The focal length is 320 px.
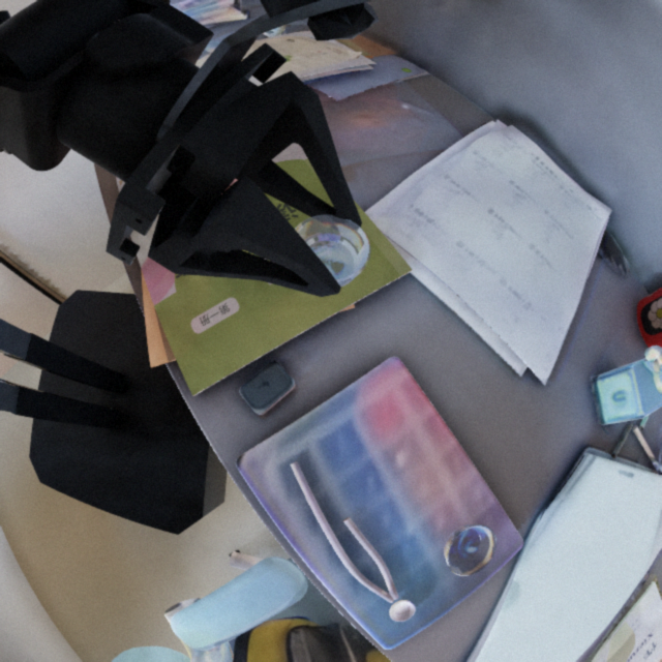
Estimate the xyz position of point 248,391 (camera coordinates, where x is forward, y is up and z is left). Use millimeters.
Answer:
(231, -45, 61)

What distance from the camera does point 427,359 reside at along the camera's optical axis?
0.854 ft

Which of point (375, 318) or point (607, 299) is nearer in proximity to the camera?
point (375, 318)

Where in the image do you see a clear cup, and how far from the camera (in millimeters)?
[469,554], 186 millimeters

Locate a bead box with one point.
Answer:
(423, 477)

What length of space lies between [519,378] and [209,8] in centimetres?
92.7

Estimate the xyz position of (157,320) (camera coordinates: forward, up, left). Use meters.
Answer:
(0.243, 0.009, 0.145)

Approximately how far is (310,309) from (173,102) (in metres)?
0.184

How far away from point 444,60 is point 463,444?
0.578 m

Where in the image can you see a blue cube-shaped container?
(628, 392)

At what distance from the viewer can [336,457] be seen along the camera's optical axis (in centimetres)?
20.9

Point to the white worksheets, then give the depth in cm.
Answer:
(504,349), 26.3 cm

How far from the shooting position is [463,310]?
10.75 inches

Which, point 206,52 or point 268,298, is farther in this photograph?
point 206,52

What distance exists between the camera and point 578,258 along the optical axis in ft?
0.956

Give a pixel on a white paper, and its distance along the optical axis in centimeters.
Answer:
(618, 533), 19.7 centimeters

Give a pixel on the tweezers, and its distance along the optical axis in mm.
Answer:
[339,550], 183 mm

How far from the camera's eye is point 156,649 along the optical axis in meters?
0.264

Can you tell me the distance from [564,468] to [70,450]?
1037mm

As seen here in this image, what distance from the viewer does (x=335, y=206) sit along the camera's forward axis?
0.158 m

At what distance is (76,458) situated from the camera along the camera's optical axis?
63.2cm

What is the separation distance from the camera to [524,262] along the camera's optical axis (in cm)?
28.5

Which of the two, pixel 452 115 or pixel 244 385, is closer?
pixel 244 385
